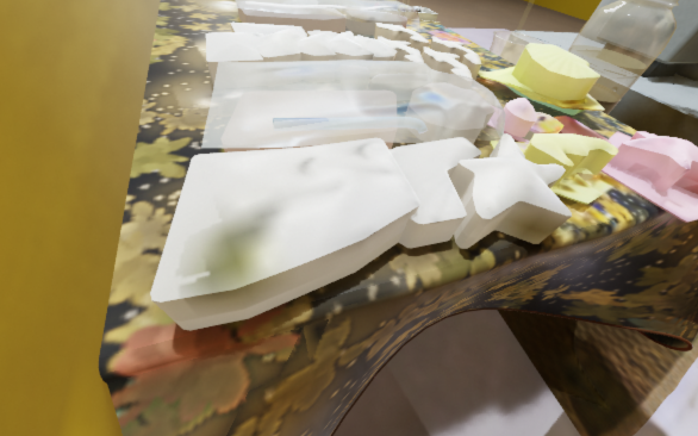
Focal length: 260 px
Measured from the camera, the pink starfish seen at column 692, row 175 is 6.7 inches away.
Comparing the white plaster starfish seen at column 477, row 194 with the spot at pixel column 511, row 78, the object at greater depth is the spot at pixel column 511, row 78.
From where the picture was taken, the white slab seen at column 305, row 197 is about 3.8 inches away.
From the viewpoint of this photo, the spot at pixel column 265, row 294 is 3.4 inches away.
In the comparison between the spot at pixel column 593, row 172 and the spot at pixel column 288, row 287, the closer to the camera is the spot at pixel column 288, row 287.
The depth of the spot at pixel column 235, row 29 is 10.1 inches.
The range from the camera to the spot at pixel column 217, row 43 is 7.8 inches.
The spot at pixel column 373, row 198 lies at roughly 4.0 inches from the camera.
